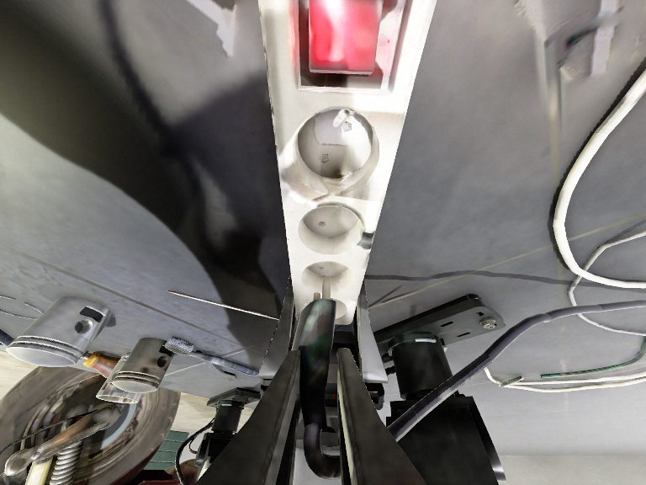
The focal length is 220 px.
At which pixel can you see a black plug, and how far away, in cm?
[317,344], 8.6 cm

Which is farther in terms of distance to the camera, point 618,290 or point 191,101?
point 618,290

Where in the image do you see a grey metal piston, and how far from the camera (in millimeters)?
(55,339), 231 millimeters

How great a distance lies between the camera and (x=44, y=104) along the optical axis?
4.76 inches

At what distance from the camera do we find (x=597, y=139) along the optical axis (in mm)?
120

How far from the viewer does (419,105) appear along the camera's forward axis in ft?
0.38

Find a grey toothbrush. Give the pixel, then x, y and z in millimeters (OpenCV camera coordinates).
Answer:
[181,344], at (-217, 157, 332)

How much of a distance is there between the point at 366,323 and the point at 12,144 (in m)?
0.27

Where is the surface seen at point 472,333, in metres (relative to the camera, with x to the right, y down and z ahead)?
(0.180, 0.109, 0.261)

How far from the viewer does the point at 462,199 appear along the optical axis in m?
0.15

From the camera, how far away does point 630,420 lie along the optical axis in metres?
0.69

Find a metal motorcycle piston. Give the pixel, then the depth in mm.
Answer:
(140, 365), 312 mm

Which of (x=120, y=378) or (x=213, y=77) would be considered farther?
(x=120, y=378)

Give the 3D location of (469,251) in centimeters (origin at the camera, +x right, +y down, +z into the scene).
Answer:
(12.9, 0.8, 19.1)

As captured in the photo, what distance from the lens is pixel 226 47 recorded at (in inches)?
4.03

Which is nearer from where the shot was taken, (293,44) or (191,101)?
(293,44)

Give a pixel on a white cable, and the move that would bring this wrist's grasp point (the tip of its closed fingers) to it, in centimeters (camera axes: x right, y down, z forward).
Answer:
[621, 114], offset (15.4, -11.5, 1.9)

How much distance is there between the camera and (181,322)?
0.30 metres

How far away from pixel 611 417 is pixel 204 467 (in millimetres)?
1144

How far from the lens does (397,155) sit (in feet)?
0.44

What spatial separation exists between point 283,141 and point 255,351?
370mm

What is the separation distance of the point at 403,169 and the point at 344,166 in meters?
0.05
